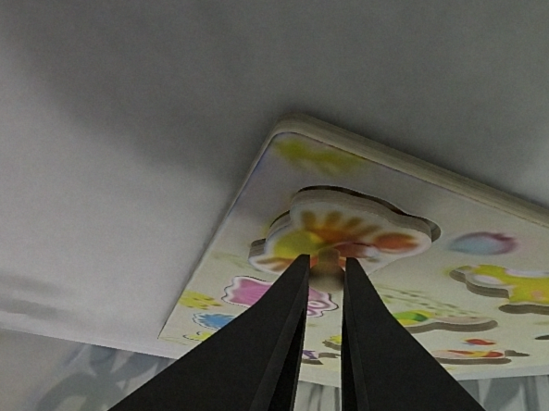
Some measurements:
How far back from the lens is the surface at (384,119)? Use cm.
It's about 7.7 centimeters away.

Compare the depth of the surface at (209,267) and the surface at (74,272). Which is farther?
The surface at (74,272) sits farther back.

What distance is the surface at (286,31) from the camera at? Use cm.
I'd say 6.3 centimeters.

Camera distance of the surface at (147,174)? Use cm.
Looks like 11.8 centimeters.

